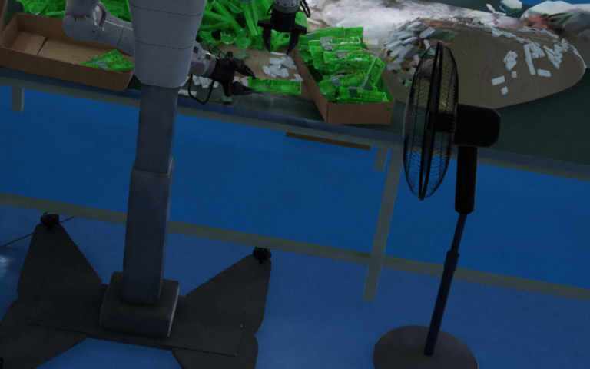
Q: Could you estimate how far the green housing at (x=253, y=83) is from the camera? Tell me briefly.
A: The estimated depth of the green housing at (x=253, y=83) from the camera is 4.50m.
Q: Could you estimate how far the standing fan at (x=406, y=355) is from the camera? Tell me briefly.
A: The estimated depth of the standing fan at (x=406, y=355) from the camera is 4.69m.
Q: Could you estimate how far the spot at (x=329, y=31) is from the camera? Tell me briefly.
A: The estimated depth of the spot at (x=329, y=31) from the camera is 4.67m.
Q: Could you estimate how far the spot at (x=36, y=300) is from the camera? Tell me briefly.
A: The estimated depth of the spot at (x=36, y=300) from the camera is 4.66m.
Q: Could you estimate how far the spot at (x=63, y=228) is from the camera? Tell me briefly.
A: The estimated depth of the spot at (x=63, y=228) from the camera is 5.00m.
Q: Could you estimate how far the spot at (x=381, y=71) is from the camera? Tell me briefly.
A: The estimated depth of the spot at (x=381, y=71) from the camera is 4.52m.
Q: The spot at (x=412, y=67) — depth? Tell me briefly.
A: From the viewpoint of this photo, the spot at (x=412, y=67) is 4.63m away.
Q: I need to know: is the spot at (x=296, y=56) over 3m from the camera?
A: Yes
